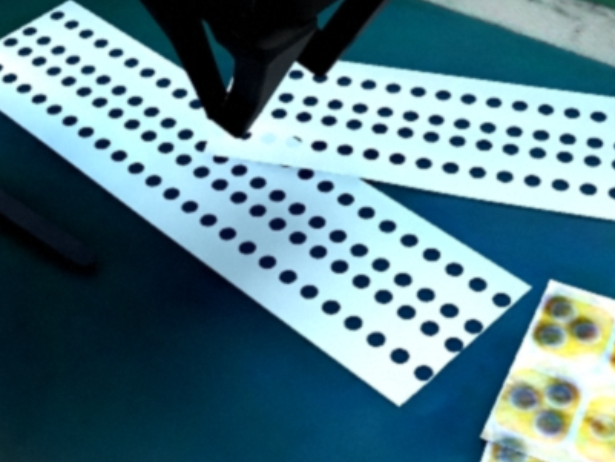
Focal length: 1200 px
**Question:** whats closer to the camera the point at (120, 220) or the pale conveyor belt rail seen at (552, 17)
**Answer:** The point at (120, 220)

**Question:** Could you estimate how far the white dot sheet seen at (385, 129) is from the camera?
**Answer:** 54.6 cm

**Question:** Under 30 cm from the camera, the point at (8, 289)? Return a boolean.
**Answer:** False

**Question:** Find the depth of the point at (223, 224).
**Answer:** 51.1 cm

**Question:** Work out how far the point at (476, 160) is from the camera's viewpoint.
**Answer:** 53.1 cm

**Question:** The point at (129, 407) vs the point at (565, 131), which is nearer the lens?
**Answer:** The point at (129, 407)

